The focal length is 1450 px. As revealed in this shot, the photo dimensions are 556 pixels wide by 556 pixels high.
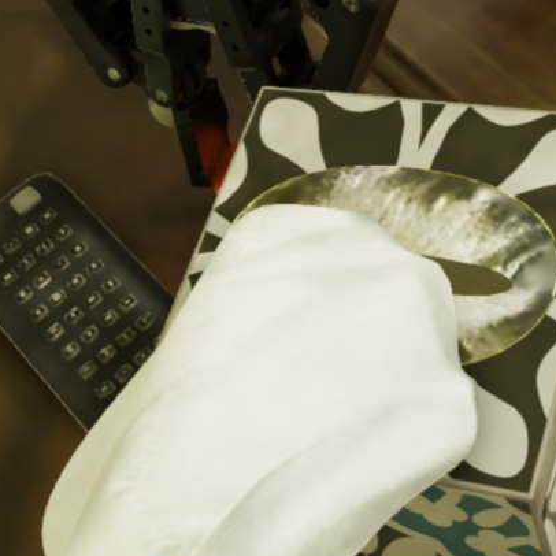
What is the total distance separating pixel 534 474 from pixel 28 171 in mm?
339

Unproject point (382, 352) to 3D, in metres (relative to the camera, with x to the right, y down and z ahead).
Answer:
(0.024, 0.017, 0.330)

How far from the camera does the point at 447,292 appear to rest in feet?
1.156

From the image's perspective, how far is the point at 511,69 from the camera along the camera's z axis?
2.114 ft

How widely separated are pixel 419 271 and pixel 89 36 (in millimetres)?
203

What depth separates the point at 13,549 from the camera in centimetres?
51.3

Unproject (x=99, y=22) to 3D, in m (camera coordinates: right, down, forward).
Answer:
(-0.063, -0.090, 0.510)

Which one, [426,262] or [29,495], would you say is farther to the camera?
[29,495]

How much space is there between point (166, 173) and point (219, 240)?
20.5 centimetres

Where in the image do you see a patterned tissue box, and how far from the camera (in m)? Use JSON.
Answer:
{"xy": [419, 407], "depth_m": 0.332}

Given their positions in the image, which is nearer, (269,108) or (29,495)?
(269,108)

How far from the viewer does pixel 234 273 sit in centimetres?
35.0

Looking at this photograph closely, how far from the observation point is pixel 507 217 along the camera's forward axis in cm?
37.5

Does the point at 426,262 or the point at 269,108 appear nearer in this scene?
the point at 426,262

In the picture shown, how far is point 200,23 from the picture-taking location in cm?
47.5

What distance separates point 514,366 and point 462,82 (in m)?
0.272

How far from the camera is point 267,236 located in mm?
362

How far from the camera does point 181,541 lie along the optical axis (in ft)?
0.861
